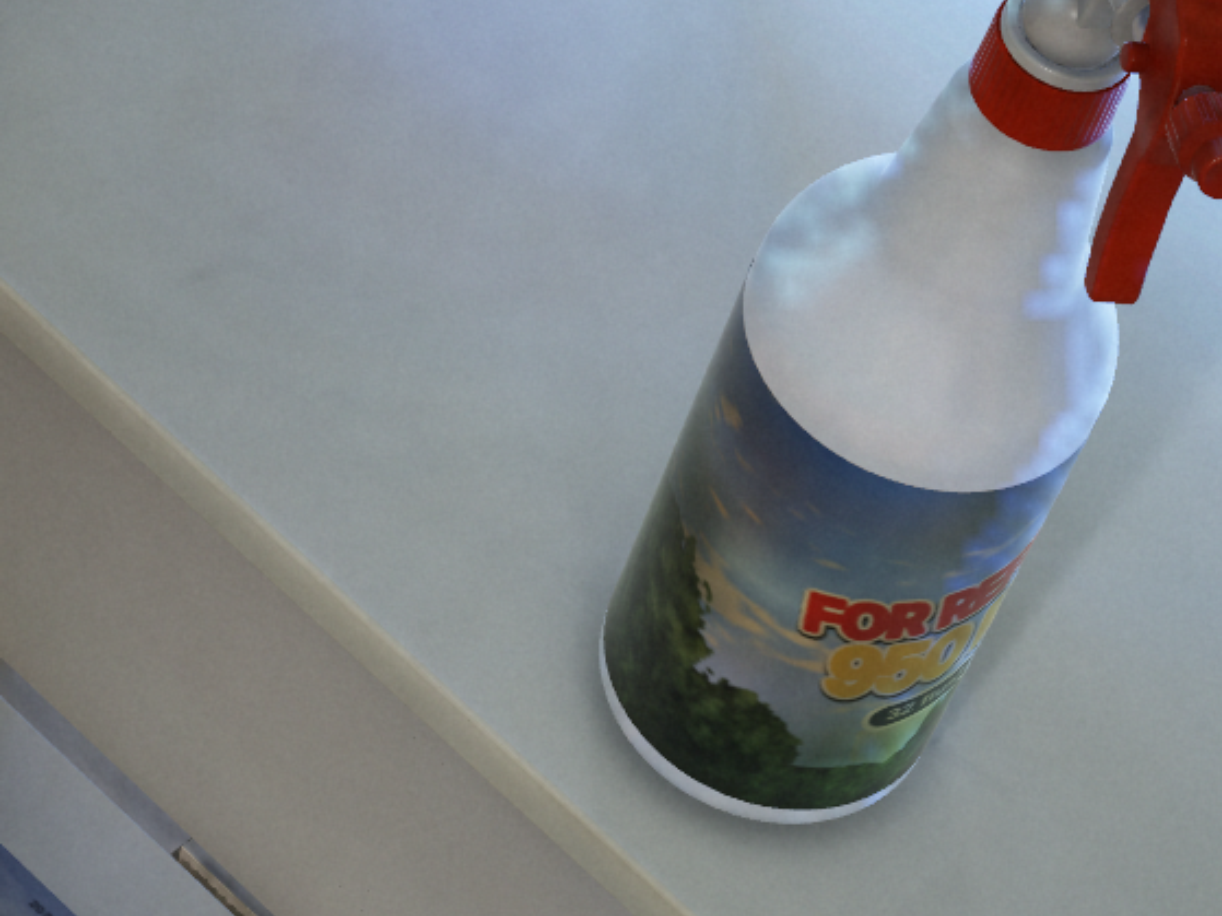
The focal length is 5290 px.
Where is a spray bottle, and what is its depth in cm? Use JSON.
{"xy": [777, 541], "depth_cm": 119.8}
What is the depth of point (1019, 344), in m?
1.16
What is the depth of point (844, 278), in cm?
115.8
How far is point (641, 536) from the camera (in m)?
1.26
